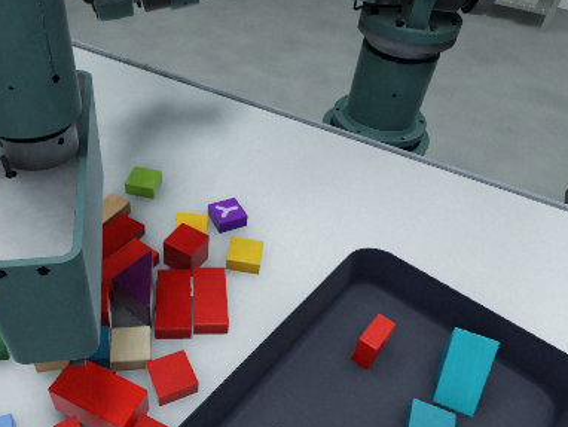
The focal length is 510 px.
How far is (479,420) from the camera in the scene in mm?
371

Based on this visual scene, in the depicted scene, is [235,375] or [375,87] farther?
[375,87]

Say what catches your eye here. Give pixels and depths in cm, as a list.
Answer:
- small wood block (128, 342): 35.7 cm
- teal block (464, 362): 37.6 cm
- red cube (183, 241): 42.0 cm
- red rectangular block (204, 284): 40.9 cm
- long red block (92, 397): 30.8 cm

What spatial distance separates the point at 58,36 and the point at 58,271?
93 mm

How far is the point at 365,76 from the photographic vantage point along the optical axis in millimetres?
703

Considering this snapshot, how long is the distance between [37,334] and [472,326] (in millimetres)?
326

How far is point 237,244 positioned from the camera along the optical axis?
0.45 m

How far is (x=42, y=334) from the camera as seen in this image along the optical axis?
21.5 centimetres

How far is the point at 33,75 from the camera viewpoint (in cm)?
19.3

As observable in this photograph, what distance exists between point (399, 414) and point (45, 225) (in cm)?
27.9

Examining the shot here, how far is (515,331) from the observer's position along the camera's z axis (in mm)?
395

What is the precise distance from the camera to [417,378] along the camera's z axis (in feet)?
1.27

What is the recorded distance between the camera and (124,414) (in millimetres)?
303

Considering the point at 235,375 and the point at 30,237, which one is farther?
the point at 235,375

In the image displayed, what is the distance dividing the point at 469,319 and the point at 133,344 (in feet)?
0.85

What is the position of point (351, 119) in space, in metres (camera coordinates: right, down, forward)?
(0.091, -0.130, 0.748)

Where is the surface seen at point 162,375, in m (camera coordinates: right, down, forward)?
(-0.086, 0.114, 0.342)
